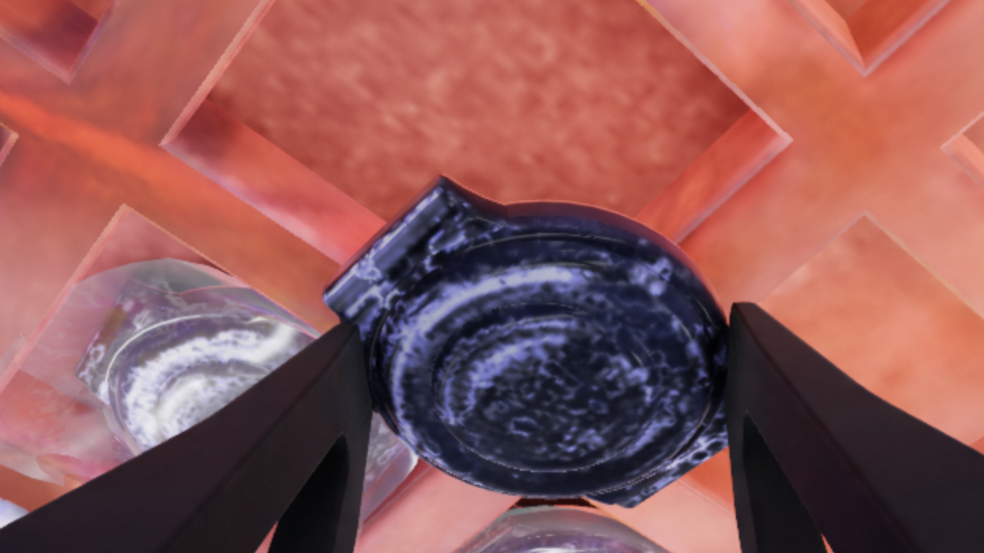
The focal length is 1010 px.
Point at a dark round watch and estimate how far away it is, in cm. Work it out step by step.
Position in the image: (551, 342)
Edge pixels: (326, 303), (726, 386)
Apparent size = sqrt((726 - 326)^2 + (386 - 303)^2) = 409 px
Actual size: about 5.1 cm
Depth = focal length * actual size / apparent size = 1010 * 5.1 / 409 = 12.6 cm
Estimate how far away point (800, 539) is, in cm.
11.1
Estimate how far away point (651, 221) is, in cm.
15.6
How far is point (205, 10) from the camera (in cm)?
12.8
